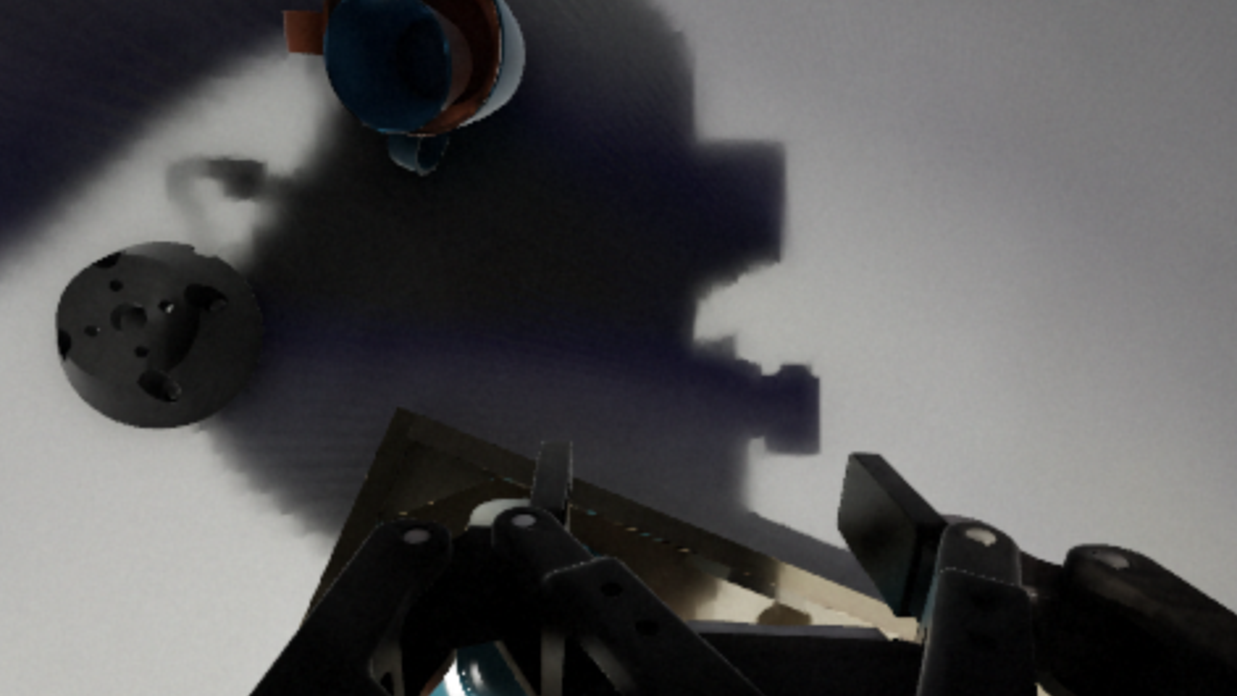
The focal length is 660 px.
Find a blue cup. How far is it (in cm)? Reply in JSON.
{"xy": [408, 64], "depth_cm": 25.3}
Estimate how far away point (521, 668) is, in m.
0.116
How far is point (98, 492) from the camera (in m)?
0.251
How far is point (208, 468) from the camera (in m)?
0.258
